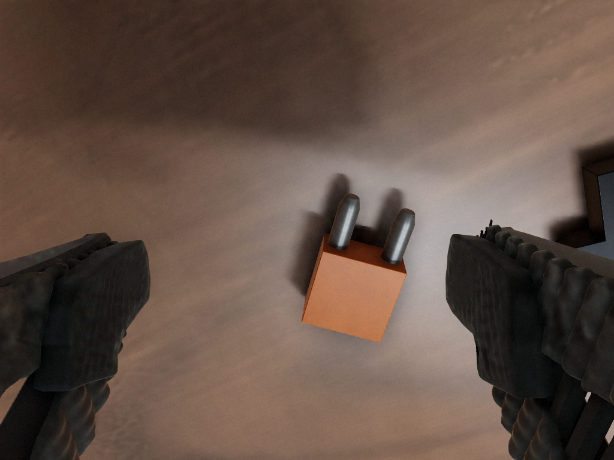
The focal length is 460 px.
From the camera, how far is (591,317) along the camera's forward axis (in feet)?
0.151

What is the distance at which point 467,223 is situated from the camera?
120 millimetres

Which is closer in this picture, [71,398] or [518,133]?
[71,398]

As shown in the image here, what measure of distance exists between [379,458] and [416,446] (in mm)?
14

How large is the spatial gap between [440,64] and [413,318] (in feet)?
0.229

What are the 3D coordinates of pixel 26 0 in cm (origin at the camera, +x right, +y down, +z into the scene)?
(-6.7, -5.5, 10.8)

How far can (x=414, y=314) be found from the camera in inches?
5.20

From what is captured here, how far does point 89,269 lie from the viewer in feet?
0.203

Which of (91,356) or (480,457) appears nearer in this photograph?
(91,356)

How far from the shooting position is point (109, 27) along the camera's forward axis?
109 mm

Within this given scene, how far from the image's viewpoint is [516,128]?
0.110m

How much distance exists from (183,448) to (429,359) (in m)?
0.092

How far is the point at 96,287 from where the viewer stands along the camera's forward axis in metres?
0.061

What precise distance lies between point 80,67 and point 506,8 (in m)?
0.102

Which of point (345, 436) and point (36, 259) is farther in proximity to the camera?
point (345, 436)

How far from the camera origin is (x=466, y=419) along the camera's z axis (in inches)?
5.72

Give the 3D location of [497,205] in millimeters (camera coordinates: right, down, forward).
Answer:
(49, -6, 118)
